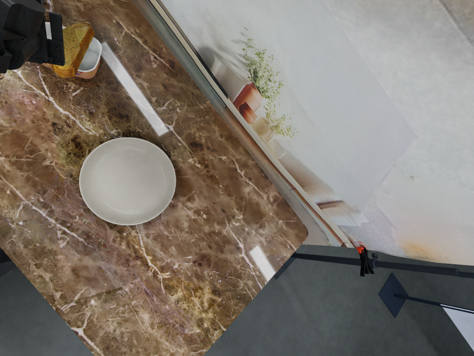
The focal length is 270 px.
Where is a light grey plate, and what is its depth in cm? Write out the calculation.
Position in the image: (117, 191)
Edge pixels: (127, 137), (127, 225)
Span in the image = 225 - 137 = 88 px
True span ≈ 25.1 cm
Depth = focal length · true span / span in the image = 270 · 25.1 / 88 = 77.0 cm
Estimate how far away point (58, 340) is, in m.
1.22
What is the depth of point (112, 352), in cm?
67.5
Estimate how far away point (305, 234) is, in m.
0.95
